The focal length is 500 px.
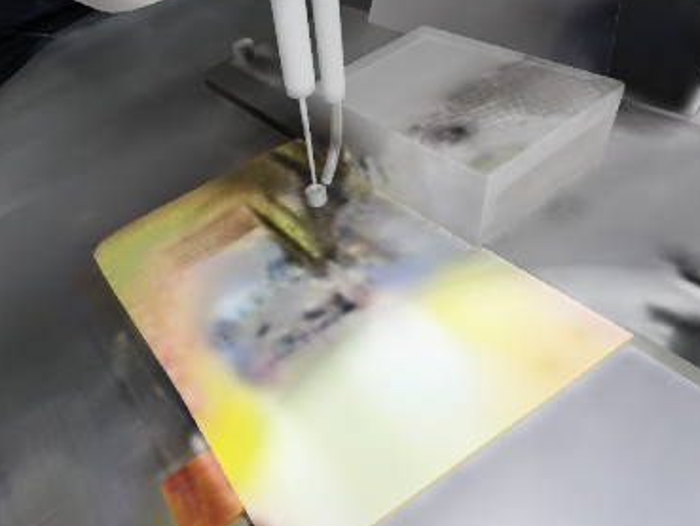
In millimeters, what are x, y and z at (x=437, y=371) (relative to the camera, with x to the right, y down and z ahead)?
(20, 25, 119)

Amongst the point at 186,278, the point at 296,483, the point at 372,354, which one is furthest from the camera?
the point at 186,278

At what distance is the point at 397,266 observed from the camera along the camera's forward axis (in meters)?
0.143

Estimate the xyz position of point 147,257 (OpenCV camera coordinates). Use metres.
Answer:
(-0.065, -0.002, 0.153)

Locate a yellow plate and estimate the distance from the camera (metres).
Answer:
(283, 338), 0.128 metres

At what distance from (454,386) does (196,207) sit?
0.341 ft

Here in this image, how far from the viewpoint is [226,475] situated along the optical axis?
10.3 cm

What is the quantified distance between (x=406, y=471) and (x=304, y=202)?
0.304 feet

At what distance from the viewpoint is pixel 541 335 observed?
12.4 centimetres

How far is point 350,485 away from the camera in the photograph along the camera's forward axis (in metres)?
0.101

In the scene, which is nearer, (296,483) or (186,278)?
(296,483)

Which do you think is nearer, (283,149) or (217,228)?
(217,228)

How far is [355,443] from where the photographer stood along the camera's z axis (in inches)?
4.22

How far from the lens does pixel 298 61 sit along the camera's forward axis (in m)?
0.112

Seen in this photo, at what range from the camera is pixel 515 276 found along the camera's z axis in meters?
0.138

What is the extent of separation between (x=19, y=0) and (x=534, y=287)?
34.1 centimetres

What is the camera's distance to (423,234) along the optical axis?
0.495 ft

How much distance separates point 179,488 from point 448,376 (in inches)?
2.58
